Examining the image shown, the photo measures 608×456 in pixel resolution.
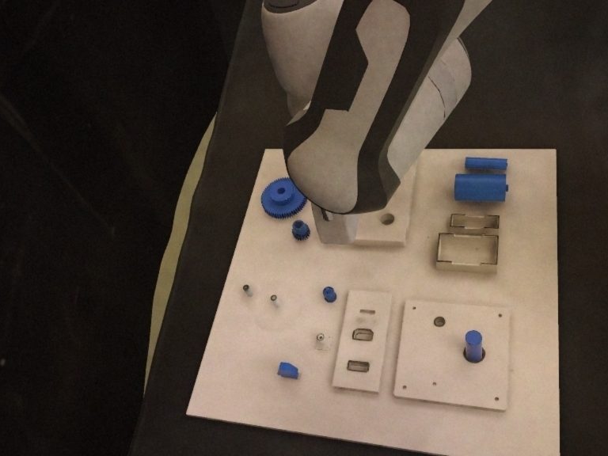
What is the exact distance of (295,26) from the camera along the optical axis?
0.488 metres

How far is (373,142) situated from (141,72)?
4.515 ft

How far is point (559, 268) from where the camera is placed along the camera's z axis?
26.85 inches

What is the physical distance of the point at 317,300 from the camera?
72.2 cm

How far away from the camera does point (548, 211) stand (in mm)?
716

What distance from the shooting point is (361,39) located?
35.0cm

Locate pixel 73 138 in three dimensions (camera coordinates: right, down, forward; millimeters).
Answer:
(-516, -199, 1356)

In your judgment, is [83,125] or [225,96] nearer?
[225,96]

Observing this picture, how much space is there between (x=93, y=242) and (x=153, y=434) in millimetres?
829

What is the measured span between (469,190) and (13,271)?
2.693 feet

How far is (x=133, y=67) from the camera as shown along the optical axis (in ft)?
5.260

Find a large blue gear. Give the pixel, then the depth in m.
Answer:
(275,198), 0.796 m

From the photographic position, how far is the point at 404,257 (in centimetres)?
72.6

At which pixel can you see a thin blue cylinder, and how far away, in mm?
[476,165], 762 mm

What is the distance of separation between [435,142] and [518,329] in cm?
28.5

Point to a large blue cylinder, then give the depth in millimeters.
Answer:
[496, 190], 716 millimeters

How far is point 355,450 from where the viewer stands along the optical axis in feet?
2.048

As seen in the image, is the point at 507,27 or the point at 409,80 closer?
the point at 409,80

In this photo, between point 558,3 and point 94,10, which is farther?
point 94,10

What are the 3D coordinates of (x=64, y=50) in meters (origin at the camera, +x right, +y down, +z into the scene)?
(-0.518, -0.385, 1.313)
